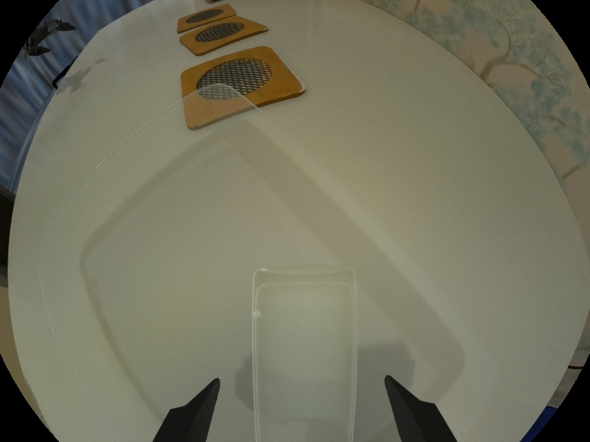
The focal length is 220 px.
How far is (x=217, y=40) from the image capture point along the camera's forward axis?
28.7 centimetres

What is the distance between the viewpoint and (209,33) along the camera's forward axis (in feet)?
1.003

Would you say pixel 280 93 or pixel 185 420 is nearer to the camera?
pixel 185 420

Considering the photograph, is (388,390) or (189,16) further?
(189,16)

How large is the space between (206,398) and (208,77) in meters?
0.334

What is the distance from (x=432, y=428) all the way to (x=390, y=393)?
0.037 meters

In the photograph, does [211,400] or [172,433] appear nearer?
[172,433]

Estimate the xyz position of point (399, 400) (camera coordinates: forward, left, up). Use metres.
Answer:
(0.073, -0.049, -0.084)

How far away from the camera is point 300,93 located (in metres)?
0.228

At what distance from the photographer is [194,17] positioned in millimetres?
361

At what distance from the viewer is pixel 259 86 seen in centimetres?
23.3

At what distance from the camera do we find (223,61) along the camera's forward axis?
25.6cm

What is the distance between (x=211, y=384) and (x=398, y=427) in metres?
0.094

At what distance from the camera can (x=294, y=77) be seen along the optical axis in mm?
237

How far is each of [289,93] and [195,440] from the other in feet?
0.962

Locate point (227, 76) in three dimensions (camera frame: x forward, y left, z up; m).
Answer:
(0.243, 0.090, 0.192)

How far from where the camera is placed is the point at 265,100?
22.1cm
